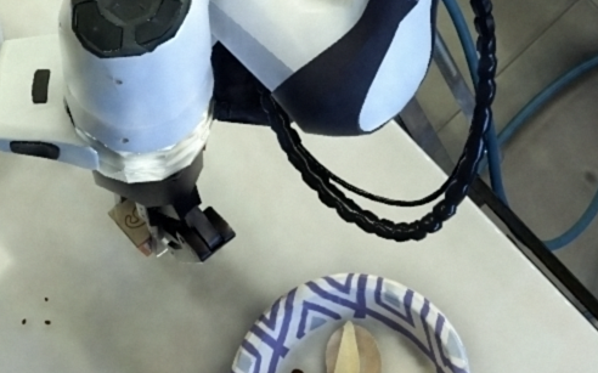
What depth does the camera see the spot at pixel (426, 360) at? The camera is 10.3 ft from the spot at pixel (426, 360).
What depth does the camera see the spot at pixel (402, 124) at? The camera is 11.8 ft from the spot at pixel (402, 124).
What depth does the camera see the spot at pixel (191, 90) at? The camera is 9.3 ft from the spot at pixel (191, 90).
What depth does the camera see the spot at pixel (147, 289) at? The camera is 10.4 ft from the spot at pixel (147, 289).
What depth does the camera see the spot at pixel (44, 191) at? The camera is 10.5 ft from the spot at pixel (44, 191).
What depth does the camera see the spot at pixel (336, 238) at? The camera is 10.4 ft from the spot at pixel (336, 238).
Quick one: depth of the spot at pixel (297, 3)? It's about 9.3 ft away.
